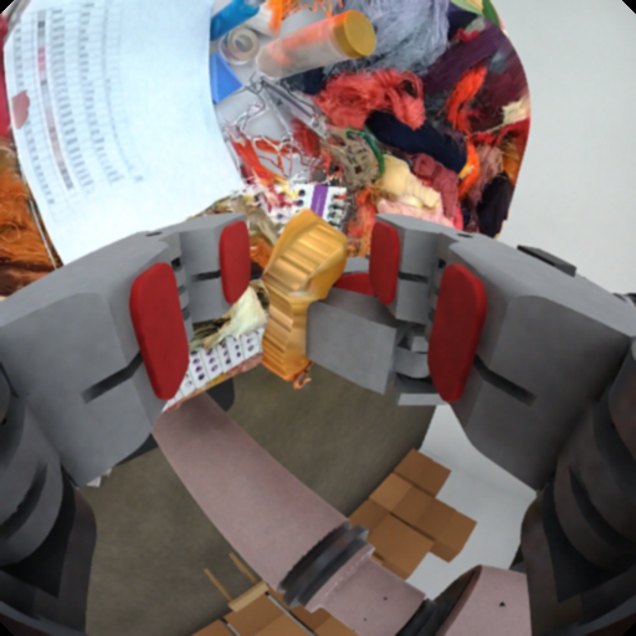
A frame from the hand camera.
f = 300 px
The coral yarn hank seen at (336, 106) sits 0.380 meters from the camera.
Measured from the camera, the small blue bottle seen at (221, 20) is 0.195 meters away.
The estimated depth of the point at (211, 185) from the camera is 0.281 meters.
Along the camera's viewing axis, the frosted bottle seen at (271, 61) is 0.270 meters out.
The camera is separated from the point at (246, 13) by 0.183 meters.
